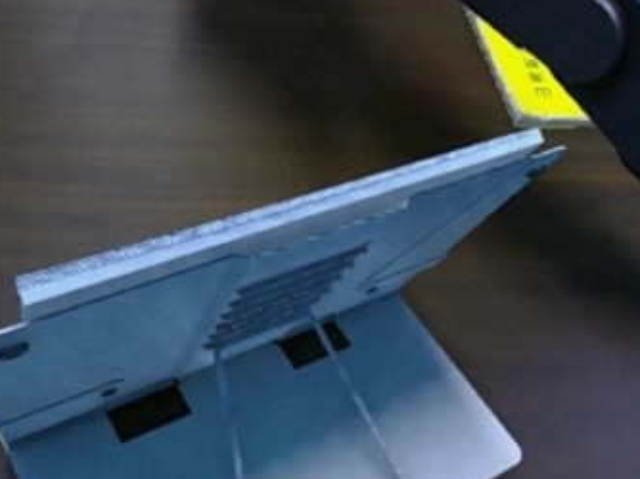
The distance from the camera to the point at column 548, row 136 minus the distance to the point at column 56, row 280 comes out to 363 mm.
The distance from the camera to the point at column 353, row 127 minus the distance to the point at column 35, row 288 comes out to 353 mm.
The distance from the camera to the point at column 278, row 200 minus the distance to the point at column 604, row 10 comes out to 150 mm.
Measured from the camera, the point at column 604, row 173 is 551 mm away.
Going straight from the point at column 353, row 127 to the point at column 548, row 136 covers 144 mm.
